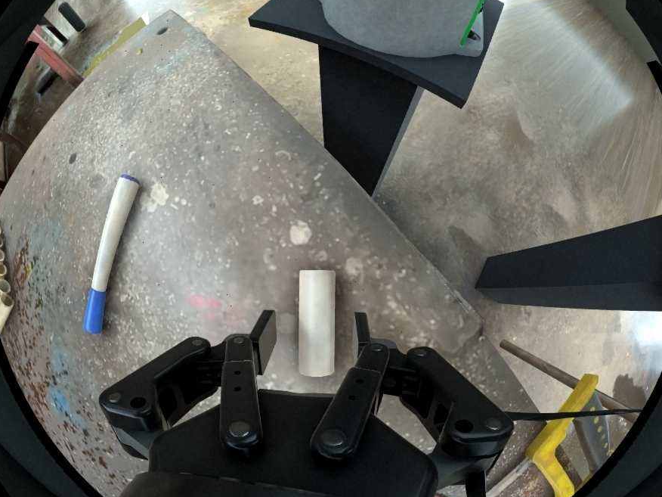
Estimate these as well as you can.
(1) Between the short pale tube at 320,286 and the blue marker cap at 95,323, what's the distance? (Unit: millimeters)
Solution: Approximately 190 mm
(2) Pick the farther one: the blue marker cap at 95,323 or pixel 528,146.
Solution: Pixel 528,146
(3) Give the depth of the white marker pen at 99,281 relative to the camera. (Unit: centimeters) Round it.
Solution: Approximately 17 cm
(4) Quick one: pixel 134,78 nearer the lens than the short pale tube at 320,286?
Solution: No
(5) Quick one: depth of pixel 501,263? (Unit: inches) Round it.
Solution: Approximately 32 in
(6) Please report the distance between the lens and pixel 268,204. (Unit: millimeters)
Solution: Approximately 193 mm
